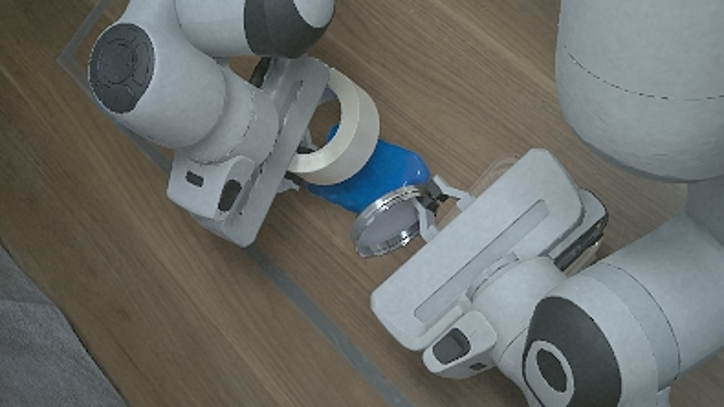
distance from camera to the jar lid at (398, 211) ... 856 mm.
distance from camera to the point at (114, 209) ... 1251 mm.
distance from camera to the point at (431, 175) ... 1048 mm.
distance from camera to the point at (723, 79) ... 439 mm.
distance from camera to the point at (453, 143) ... 1044 mm.
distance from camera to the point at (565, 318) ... 635 mm.
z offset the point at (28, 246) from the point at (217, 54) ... 487 mm.
